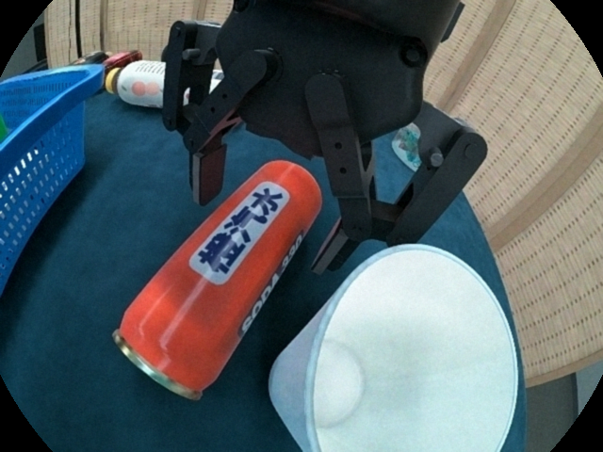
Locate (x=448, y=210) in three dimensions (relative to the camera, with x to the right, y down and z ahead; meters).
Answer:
(0.207, -0.022, 0.282)

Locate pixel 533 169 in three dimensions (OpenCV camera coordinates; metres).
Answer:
(0.638, -0.154, 0.393)

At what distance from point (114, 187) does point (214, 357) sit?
6.90 inches

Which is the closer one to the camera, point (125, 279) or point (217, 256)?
point (217, 256)

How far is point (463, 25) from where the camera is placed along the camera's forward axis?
1.330 feet

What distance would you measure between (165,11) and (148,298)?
3.436ft

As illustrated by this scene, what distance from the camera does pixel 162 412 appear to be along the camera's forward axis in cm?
8.3

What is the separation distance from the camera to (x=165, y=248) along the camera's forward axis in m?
0.145

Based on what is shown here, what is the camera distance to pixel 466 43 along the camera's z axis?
444 millimetres

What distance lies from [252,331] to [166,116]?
0.440ft

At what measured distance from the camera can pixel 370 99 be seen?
0.063 meters

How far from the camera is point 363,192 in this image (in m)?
0.079

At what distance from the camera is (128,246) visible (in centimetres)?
13.5

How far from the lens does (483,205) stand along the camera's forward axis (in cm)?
56.8

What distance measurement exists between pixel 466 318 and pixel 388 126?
3.09 inches

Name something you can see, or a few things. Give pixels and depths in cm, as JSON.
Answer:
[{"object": "orange drink can", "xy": [225, 260], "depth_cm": 9.7}, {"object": "pale blue mug", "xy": [376, 379], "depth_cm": 11.3}, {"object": "blue basket", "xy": [59, 135], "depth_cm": 10.2}]

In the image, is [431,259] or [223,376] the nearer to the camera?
[431,259]

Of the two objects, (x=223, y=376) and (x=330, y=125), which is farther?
(x=223, y=376)
